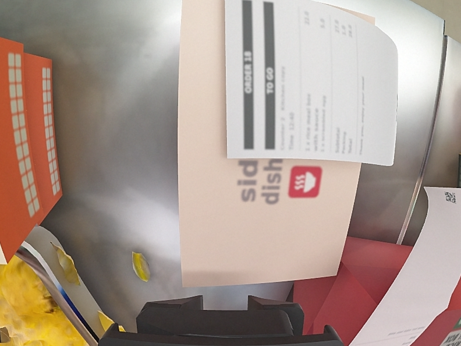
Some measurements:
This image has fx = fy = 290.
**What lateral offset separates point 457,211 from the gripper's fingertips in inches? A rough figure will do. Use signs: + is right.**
8

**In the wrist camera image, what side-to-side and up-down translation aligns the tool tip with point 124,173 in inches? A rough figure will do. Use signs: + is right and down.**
(-3, -4)

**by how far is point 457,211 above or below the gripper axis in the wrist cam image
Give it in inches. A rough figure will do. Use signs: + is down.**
-3

